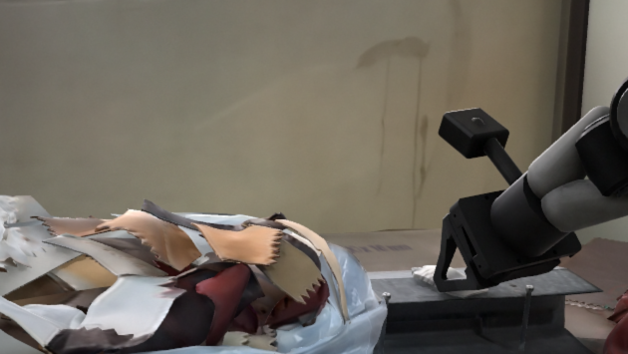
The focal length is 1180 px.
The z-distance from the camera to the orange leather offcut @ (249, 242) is 79 cm.
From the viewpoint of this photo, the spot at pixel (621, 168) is 85 cm away.
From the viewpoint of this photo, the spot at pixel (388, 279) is 104 cm away.
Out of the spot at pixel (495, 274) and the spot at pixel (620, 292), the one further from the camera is the spot at pixel (620, 292).
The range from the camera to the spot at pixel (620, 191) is 86 cm.
